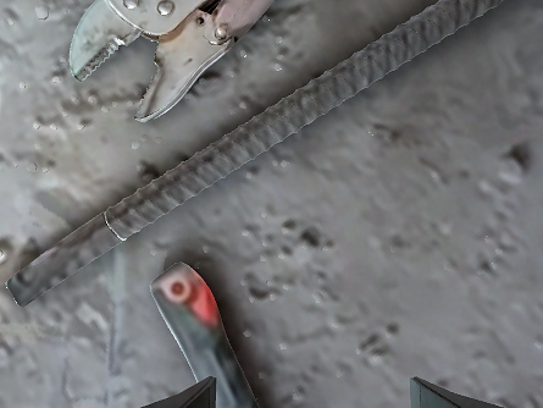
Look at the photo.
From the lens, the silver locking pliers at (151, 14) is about 26 cm away.
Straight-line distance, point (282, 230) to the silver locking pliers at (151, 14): 14 cm.
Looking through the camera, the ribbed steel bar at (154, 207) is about 25 cm away.
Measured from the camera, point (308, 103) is 24 cm away.
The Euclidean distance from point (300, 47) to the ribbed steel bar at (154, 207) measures 12 cm.
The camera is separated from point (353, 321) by 25 cm.
